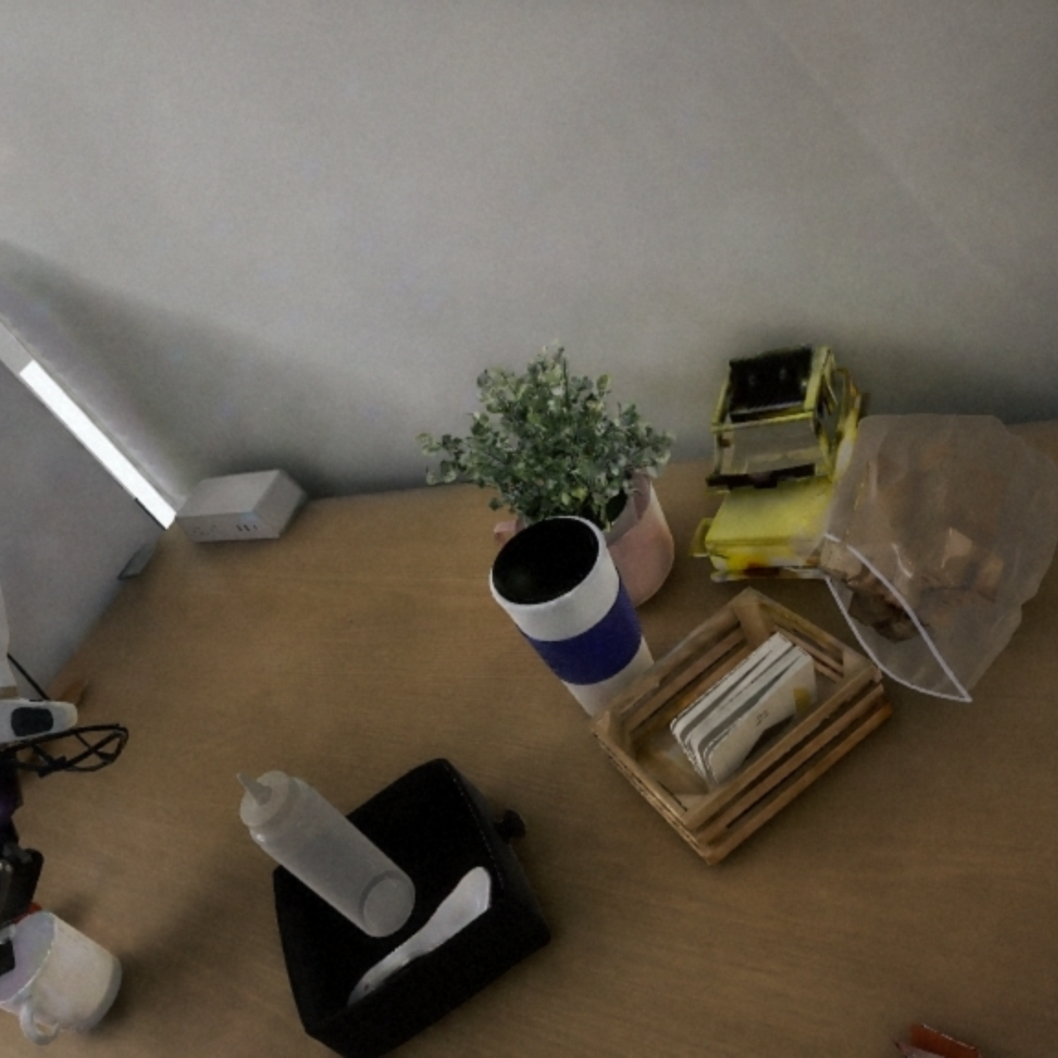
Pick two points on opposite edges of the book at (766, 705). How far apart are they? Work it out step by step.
Physical span ≈ 9.4 cm
Edges: (698, 765), (813, 666)
Apparent span = sqrt((813 - 698)^2 + (765 - 666)^2) = 152 px
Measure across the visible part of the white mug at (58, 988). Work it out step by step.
Physical span ≈ 8.9 cm
Edges: (14, 958), (100, 1017)
Apparent span = sqrt((100 - 14)^2 + (1017 - 958)^2) = 104 px
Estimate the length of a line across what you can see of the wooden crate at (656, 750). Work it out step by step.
Physical span ≈ 16.3 cm
Edges: (646, 797), (831, 637)
Apparent span = sqrt((831 - 646)^2 + (797 - 637)^2) = 245 px
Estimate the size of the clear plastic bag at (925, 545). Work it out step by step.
Physical span ≈ 18.8 cm
Edges: (864, 648), (1000, 420)
Apparent span = sqrt((1000 - 864)^2 + (648 - 420)^2) = 265 px
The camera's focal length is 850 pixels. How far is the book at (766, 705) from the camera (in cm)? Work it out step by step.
Distance from the camera = focal length * physical span / apparent span = 850 * 9.4 / 152 = 52.6 cm
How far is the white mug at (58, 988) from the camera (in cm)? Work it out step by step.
Distance from the camera = focal length * physical span / apparent span = 850 * 8.9 / 104 = 72.7 cm
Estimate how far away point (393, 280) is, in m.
0.86
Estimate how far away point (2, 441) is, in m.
1.18
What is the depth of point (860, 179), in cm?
62.8
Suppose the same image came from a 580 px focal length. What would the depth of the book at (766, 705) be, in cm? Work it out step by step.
Distance from the camera = focal length * physical span / apparent span = 580 * 9.4 / 152 = 35.9 cm
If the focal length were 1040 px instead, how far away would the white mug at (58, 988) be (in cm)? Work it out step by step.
Distance from the camera = focal length * physical span / apparent span = 1040 * 8.9 / 104 = 89.0 cm
